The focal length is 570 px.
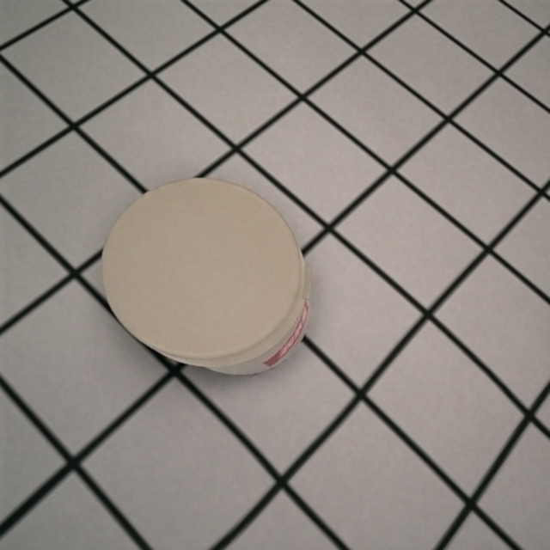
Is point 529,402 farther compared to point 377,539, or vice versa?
point 529,402

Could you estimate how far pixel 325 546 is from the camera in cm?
16.4

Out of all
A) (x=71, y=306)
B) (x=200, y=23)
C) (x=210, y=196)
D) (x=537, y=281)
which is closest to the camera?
(x=210, y=196)

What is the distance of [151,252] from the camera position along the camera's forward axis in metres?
0.152

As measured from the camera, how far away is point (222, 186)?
0.533ft

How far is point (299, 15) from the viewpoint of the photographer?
0.242m

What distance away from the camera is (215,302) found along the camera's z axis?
149 mm

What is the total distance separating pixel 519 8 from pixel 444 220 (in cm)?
12.1

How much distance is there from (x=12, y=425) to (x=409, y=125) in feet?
0.576

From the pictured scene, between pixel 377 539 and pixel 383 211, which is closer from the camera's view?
pixel 377 539

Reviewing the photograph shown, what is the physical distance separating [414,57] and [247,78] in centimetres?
7.2

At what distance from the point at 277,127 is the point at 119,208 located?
67 mm

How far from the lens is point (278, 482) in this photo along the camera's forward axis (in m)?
0.169

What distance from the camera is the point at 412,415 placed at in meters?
0.181

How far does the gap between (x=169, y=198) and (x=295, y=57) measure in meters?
0.107

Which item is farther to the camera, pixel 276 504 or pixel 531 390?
pixel 531 390

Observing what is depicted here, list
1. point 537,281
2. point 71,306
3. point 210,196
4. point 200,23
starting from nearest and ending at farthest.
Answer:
point 210,196 < point 71,306 < point 537,281 < point 200,23

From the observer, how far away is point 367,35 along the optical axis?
24.2cm

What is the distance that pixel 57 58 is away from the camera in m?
0.220

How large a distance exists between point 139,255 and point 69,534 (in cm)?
8.0

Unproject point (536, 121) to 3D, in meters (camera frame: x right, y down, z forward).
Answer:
(0.107, -0.063, 0.234)

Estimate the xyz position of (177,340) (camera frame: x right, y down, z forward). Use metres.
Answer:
(-0.024, 0.016, 0.144)

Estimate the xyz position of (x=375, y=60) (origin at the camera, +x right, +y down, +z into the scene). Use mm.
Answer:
(42, -89, 237)
